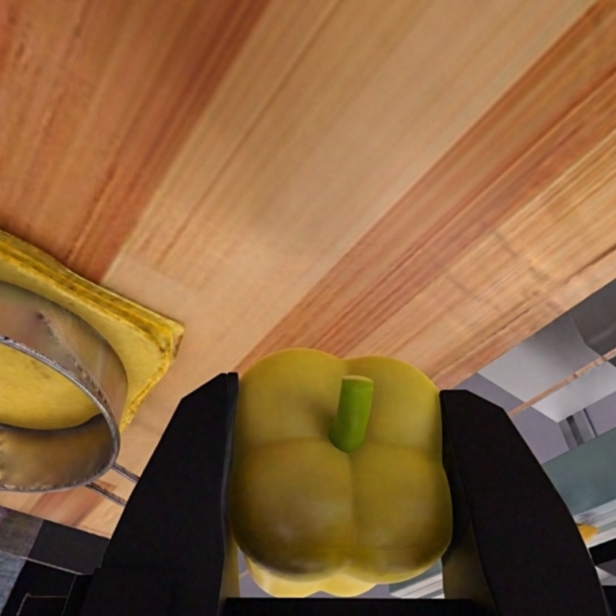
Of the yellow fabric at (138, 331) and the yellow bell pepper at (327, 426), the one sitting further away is the yellow fabric.
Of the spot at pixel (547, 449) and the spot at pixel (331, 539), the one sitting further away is the spot at pixel (547, 449).
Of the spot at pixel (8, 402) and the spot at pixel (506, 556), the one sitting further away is the spot at pixel (8, 402).
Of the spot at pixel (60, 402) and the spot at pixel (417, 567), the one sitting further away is the spot at pixel (60, 402).
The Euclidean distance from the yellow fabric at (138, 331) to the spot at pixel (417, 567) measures 14 cm.
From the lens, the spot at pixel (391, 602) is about 7 cm away.
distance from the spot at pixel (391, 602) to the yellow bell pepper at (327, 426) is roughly 3 cm
